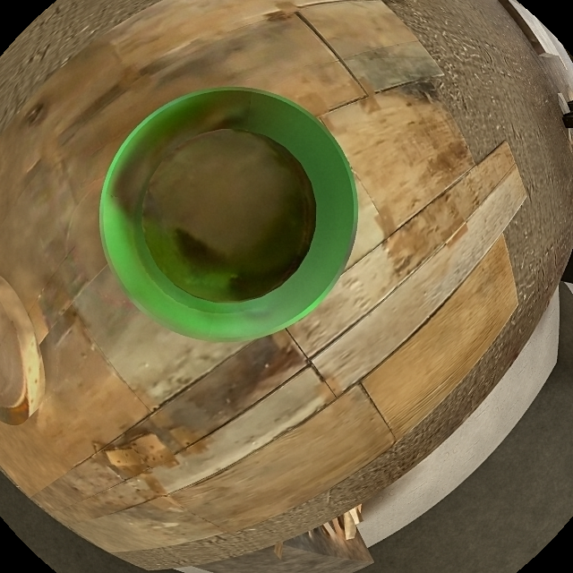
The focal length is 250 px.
how much behind point x=277, y=273 is the brown scrap near x=149, y=455
A rough figure will do.
Around 7 cm.
depth of point x=147, y=160
A rough figure will do.
Around 7 cm.
Given 9 cm, is point x=269, y=363 nearer the camera than that? Reply YES or NO.
NO.
Depth of point x=173, y=239 from the viewer? A rough figure will do.
Around 7 cm.
Please determine how far apart the brown scrap near x=149, y=455 and point x=269, y=363 are. A rough figure will do.
Around 13 cm.
which is deeper point x=335, y=190 or point x=286, y=349
Point x=286, y=349.
distance camera point x=349, y=436
A rough figure will do.
Around 19 cm.
